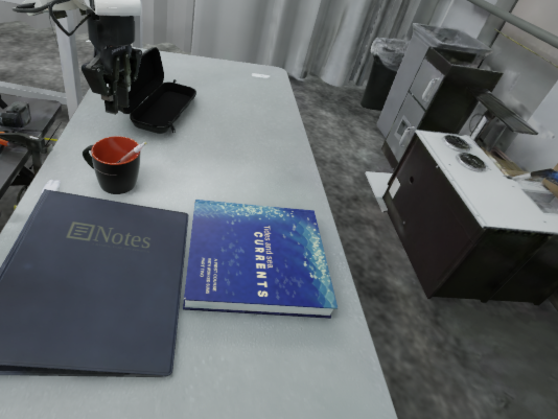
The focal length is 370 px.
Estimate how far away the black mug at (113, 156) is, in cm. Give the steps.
Physical span ≈ 11.4 cm
Opposite edges: (104, 138), (130, 190)
Span in pixels = √((130 - 104)² + (190 - 138)²) = 58 px
Distance = focal length · physical span / span in pixels = 370 · 11.4 / 58 = 72.7 cm
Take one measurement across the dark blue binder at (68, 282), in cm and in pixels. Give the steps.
Physical span ≈ 29.3 cm
Opposite edges: (59, 375), (77, 194)
Span in pixels = √((77 - 59)² + (375 - 194)²) = 182 px
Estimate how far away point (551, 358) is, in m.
1.447
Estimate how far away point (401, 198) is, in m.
1.853
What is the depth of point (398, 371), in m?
1.307
